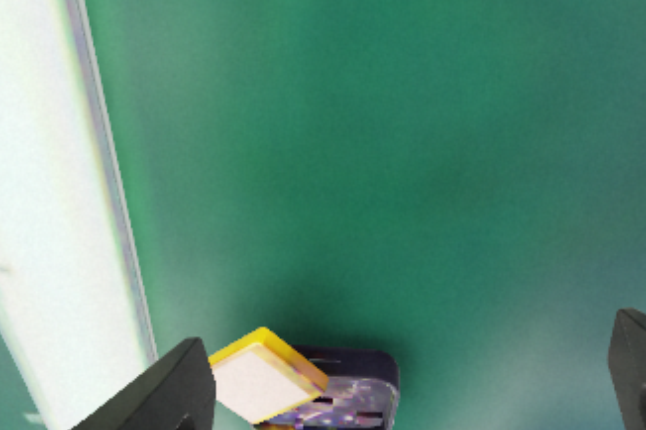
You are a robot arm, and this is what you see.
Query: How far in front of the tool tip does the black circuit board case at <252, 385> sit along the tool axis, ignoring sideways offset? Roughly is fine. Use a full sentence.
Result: In the gripper's forward direction, the gap from the tips to the black circuit board case at <252, 385> measures 3 cm.
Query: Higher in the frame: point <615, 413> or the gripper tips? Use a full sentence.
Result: In the frame, the gripper tips appear higher than point <615, 413>.
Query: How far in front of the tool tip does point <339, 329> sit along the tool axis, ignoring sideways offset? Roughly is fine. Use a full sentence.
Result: In the gripper's forward direction, the gap from the tips to point <339, 329> measures 6 cm.
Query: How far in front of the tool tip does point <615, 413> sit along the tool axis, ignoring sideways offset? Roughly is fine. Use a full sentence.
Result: In the gripper's forward direction, the gap from the tips to point <615, 413> measures 7 cm.
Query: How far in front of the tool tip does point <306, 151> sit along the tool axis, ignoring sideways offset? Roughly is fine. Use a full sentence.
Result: In the gripper's forward direction, the gap from the tips to point <306, 151> measures 5 cm.
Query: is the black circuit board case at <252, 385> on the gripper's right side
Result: No.
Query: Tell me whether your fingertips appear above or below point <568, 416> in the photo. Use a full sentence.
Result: The fingertips appear above point <568, 416> in the photo.
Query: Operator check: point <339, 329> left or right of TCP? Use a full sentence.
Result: Relative to the gripper, point <339, 329> is on the left.
